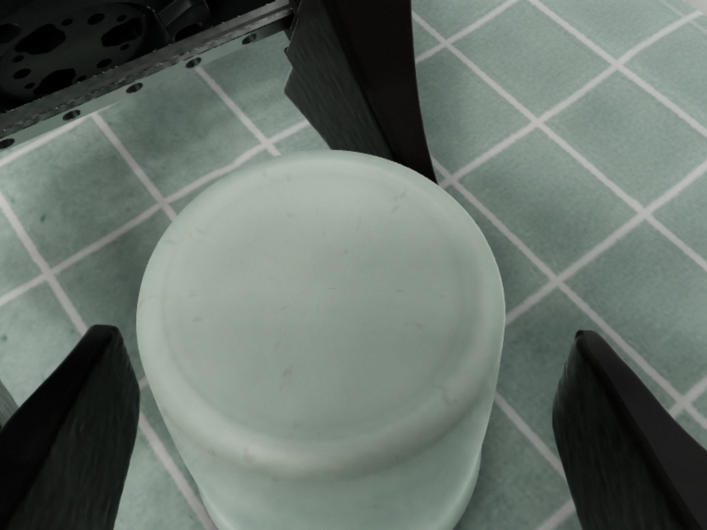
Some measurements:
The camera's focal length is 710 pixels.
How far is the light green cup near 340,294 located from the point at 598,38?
187 millimetres

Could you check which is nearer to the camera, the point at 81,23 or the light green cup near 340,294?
the light green cup near 340,294

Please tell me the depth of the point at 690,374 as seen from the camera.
195 millimetres

